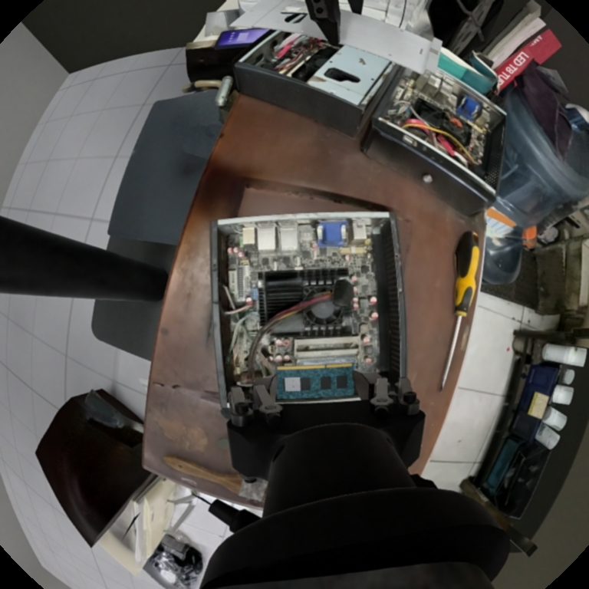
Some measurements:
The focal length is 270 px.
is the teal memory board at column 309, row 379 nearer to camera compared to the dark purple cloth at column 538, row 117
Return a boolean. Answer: true
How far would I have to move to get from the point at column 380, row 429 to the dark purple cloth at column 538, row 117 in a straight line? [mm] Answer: 570 mm
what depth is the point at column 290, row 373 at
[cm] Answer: 22.0 cm
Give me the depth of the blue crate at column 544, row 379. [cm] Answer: 83.1 cm
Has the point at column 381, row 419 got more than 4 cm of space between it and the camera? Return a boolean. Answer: true
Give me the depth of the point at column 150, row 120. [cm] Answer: 56.5 cm
